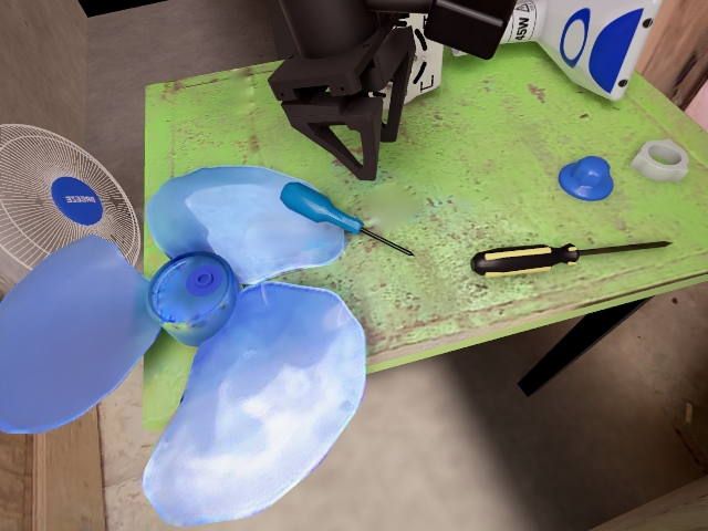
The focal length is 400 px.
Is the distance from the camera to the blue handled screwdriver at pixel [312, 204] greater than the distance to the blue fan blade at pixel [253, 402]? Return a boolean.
True
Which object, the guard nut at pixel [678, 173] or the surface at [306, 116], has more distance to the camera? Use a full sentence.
Looking at the guard nut at pixel [678, 173] and the surface at [306, 116], the one further back is the guard nut at pixel [678, 173].
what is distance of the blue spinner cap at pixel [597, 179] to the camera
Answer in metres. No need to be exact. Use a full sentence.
The blue spinner cap at pixel [597, 179] has a depth from the camera of 0.41 metres.
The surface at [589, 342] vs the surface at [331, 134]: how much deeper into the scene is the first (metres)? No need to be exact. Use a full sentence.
Along the optical axis, the surface at [589, 342] is offset behind the surface at [331, 134] by 0.34 metres.
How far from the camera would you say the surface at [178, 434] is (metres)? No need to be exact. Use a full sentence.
By my estimate, the surface at [178, 434] is 0.31 metres from the camera.
